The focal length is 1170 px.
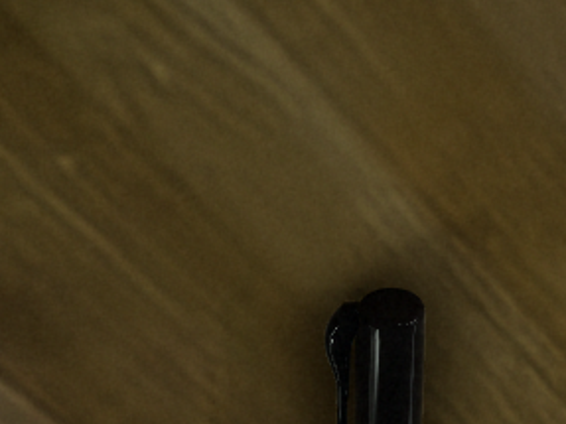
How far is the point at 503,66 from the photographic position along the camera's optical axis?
0.191 metres

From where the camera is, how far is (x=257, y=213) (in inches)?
7.91

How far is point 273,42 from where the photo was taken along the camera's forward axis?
0.608 feet

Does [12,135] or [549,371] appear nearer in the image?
[12,135]

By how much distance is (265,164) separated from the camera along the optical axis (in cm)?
19.6

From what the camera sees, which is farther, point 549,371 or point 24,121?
point 549,371

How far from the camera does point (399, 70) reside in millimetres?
190

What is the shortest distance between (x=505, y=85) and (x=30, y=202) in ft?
0.267

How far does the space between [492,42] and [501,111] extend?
0.013 m

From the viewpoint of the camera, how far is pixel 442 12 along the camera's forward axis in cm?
18.6

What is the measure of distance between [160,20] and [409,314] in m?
0.065

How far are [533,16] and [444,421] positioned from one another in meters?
0.082

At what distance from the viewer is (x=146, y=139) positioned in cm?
19.2

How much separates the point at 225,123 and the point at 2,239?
1.73 inches

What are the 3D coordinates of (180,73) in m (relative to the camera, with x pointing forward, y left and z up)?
(0.187, 0.016, 0.022)

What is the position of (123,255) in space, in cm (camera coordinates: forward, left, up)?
(20.3, 2.8, -0.8)

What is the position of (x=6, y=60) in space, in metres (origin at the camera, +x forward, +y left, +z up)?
(0.183, 0.044, 0.024)

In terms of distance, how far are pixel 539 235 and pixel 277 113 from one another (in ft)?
0.174

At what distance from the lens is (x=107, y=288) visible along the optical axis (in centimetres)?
20.6

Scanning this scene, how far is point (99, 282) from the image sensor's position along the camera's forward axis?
205mm
